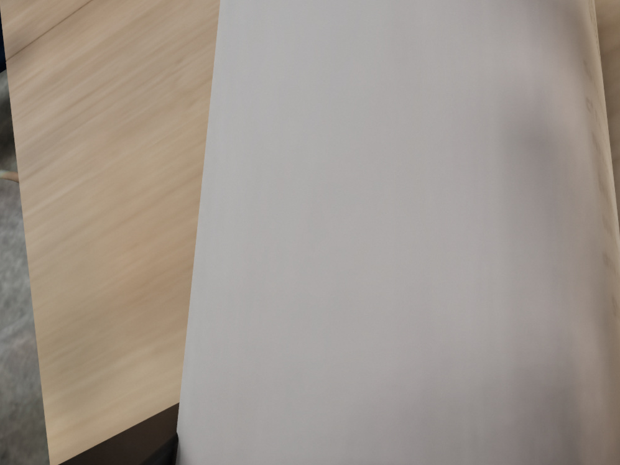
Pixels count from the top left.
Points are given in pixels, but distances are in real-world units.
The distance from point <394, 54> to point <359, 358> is 38 mm.
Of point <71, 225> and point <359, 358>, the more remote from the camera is point <71, 225>.
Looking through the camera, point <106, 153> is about 198 mm away.
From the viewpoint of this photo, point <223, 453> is 82 mm away.
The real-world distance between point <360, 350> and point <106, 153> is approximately 140 mm.
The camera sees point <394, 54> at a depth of 89 mm.
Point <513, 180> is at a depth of 79 mm.
